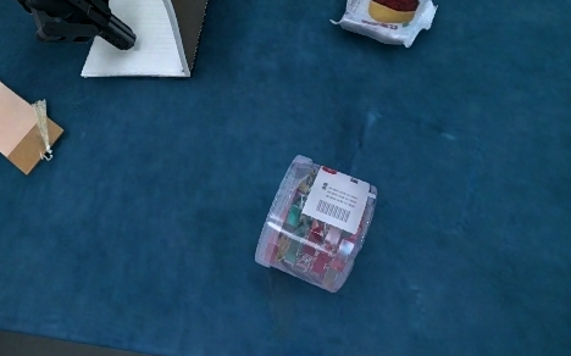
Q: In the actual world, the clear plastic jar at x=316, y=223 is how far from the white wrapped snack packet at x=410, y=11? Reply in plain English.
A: Around 30.8 cm, point to point.
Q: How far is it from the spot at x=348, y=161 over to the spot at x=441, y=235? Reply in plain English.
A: Estimated: 11.5 cm.
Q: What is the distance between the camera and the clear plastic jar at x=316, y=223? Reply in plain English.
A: 25.0 cm or so.
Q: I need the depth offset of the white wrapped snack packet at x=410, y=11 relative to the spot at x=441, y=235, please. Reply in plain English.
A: 7.4 cm more distance.
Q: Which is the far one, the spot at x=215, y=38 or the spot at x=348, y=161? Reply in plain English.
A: The spot at x=215, y=38 sits farther back.
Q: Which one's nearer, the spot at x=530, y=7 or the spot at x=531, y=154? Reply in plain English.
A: The spot at x=531, y=154 is nearer the lens.
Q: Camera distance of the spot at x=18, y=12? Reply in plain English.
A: The depth is 46.7 cm.
